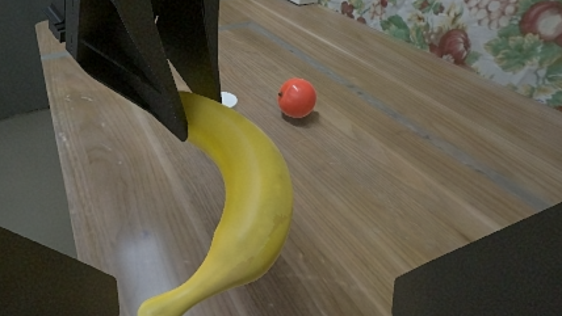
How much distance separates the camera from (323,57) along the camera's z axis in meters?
0.633

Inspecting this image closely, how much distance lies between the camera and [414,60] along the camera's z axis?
652mm

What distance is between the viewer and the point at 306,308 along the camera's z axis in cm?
25.2

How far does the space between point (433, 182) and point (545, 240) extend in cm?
37.6

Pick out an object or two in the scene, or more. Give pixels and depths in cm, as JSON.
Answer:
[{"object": "yellow banana", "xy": [242, 235], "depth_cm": 12.5}, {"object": "red apple", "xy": [297, 105], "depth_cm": 42.4}]

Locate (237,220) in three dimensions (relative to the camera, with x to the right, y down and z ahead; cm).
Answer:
(-2.0, 2.9, 13.0)

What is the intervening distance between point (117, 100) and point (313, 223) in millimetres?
366

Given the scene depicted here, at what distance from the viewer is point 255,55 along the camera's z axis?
2.013 feet

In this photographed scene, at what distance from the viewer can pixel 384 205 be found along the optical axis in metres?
0.348

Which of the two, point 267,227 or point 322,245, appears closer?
point 267,227

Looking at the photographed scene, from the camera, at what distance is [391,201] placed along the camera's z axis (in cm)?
35.4

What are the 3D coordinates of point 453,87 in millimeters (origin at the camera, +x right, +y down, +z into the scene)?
(318, -130, 578)

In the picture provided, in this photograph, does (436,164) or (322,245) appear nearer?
(322,245)

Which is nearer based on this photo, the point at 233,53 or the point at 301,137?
the point at 301,137

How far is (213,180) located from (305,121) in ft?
0.591

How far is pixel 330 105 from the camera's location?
0.496 metres

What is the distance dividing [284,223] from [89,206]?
0.271 m

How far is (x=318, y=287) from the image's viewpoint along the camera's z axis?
26.7cm
